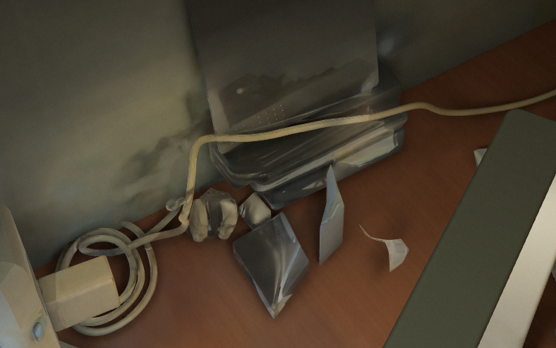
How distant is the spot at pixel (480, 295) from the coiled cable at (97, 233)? 19.3 inches
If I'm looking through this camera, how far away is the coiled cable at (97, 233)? 33.6 inches
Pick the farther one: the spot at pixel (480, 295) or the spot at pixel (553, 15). the spot at pixel (553, 15)
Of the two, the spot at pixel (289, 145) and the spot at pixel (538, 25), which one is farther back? the spot at pixel (538, 25)
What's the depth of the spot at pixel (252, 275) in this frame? 32.3 inches
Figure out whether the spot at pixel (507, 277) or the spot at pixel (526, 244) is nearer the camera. the spot at pixel (507, 277)
